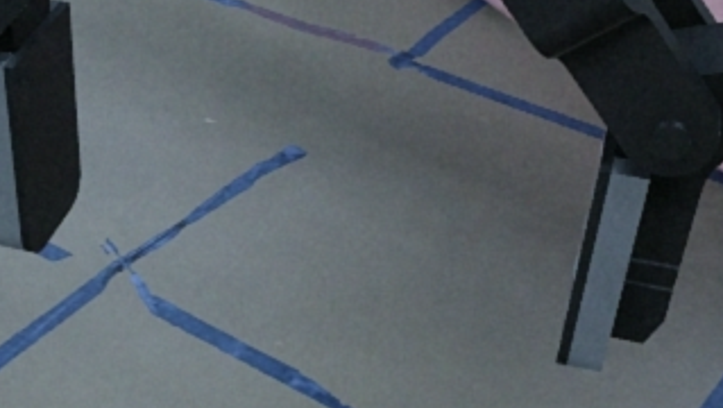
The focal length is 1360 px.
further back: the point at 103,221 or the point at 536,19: point at 103,221
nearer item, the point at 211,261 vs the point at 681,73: point at 681,73
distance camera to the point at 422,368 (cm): 55
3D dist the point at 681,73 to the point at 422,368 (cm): 38
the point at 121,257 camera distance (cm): 59
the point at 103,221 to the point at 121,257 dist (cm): 3
